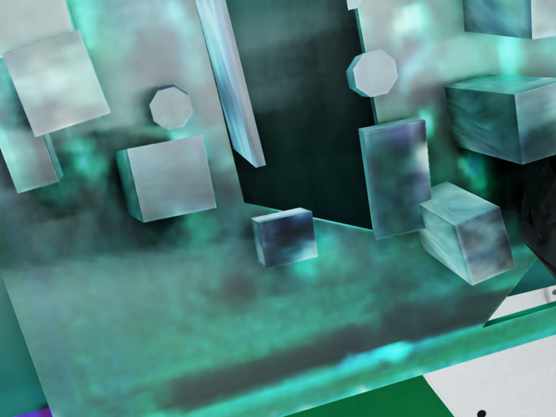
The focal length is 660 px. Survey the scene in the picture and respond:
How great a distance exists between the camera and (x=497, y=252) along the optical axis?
3.37 inches

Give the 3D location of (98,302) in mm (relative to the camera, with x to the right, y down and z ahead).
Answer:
(-25, 13, 92)

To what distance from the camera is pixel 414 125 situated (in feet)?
0.293

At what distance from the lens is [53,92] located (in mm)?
70

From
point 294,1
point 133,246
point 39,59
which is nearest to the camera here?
point 39,59

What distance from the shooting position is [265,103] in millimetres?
118

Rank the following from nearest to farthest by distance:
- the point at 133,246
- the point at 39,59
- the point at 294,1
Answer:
the point at 39,59 → the point at 133,246 → the point at 294,1

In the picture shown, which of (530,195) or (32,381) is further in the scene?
(32,381)

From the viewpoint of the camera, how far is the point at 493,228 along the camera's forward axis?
0.085 metres

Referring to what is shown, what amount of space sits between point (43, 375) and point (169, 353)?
0.059ft

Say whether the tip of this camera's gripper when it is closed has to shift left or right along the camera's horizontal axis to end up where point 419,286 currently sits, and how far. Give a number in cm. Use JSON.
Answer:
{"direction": "right", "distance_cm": 2.5}

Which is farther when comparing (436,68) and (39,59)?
(436,68)

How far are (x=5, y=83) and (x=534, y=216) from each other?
0.239 feet

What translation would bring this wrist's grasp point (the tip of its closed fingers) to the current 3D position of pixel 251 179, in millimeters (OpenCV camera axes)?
(-1, -1, 27)

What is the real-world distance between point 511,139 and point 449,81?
16 mm

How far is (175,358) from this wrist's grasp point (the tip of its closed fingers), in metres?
0.029

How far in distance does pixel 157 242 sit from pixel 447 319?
4.6cm

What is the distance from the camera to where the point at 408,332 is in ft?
0.335

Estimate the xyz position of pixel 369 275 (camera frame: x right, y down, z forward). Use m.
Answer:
(0.014, 0.010, 0.099)

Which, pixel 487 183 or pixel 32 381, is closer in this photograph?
pixel 487 183

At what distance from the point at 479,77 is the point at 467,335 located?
4.0 cm

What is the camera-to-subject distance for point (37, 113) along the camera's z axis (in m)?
0.070

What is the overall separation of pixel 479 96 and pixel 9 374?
9.7 centimetres

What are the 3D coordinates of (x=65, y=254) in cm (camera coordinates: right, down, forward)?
(-2.9, 0.6, 9.0)

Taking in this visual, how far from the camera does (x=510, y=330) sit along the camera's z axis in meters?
0.105

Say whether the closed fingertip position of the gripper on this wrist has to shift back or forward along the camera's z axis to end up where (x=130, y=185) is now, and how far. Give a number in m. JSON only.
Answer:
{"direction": "back", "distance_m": 0.017}

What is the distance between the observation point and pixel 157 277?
93 mm
